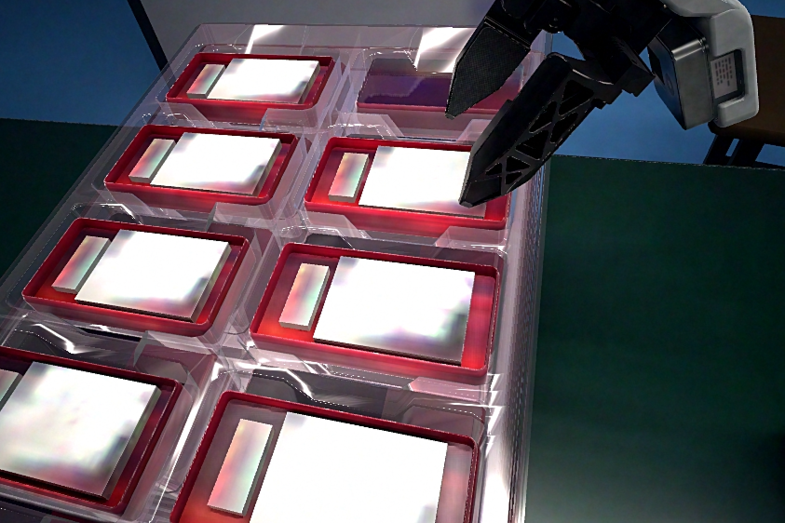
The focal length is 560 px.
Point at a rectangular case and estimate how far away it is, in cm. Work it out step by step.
Position in the image: (400, 327)
Endpoints: (260, 299), (493, 327)
Size in pixels = √((493 − 260)² + (327 − 299)²) = 235 px
True size ≈ 11.6 cm
Depth = focal length × true size / size in pixels = 560 × 11.6 / 235 = 27.6 cm
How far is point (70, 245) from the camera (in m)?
0.329
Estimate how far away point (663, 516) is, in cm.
31.1
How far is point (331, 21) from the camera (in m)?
1.460
